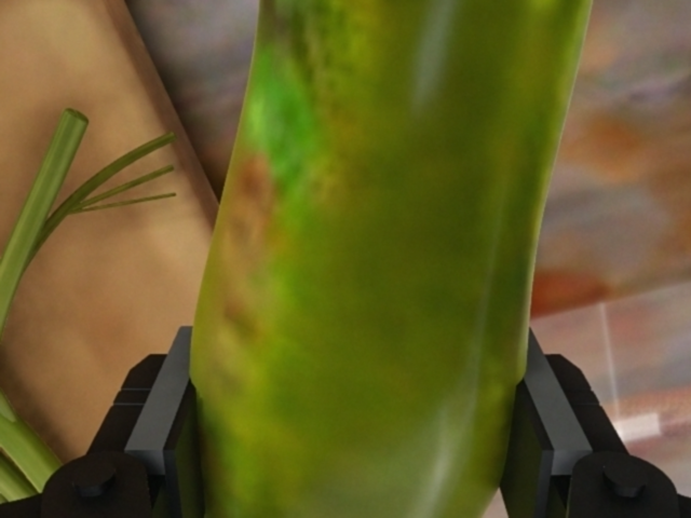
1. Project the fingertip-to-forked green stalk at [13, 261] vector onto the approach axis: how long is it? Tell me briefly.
Around 3.3 inches forward.
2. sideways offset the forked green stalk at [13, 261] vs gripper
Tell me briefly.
Estimate: 3.9 inches left.
